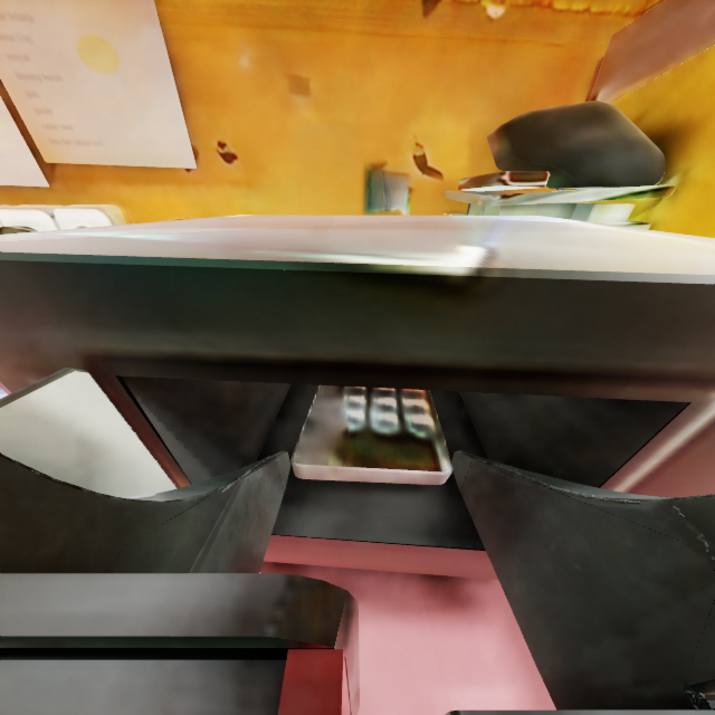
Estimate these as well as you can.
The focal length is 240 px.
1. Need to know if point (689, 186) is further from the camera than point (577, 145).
No
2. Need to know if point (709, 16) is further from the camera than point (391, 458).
Yes
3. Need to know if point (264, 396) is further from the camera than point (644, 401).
Yes
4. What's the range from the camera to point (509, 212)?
0.268 m
